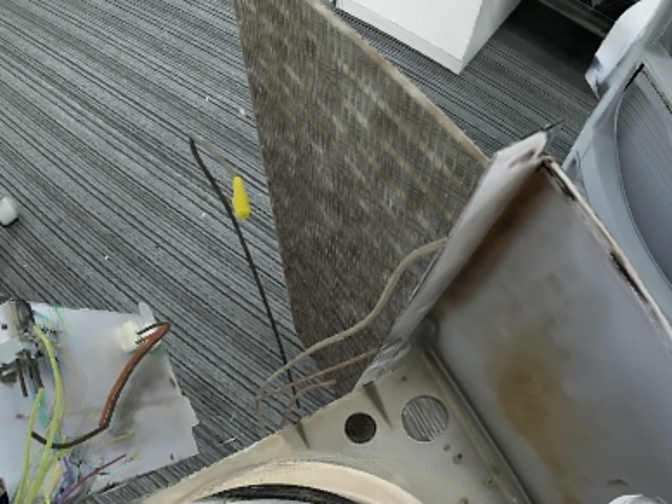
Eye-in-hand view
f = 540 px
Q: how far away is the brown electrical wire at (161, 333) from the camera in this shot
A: It's about 0.49 meters away.
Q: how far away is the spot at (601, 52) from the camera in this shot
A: It's about 0.62 meters away.
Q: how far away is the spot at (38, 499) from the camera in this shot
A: It's about 0.29 meters away.
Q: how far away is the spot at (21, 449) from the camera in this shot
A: It's about 0.30 meters away.
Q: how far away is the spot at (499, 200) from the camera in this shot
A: It's about 0.18 meters away.
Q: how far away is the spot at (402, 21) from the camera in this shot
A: It's about 1.27 meters away.
